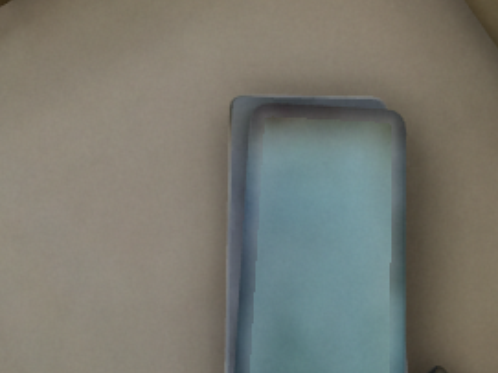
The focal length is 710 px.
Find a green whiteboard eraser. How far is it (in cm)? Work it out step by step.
Position in the image: (294, 289)
Edge pixels: (226, 314), (406, 314)
Span in the image = 406 - 226 = 180 px
Real span: about 4.5 cm
Depth = focal length * real span / span in the image = 710 * 4.5 / 180 = 17.8 cm
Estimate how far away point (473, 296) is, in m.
0.202
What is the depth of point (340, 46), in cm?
21.5
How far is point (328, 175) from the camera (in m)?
0.176
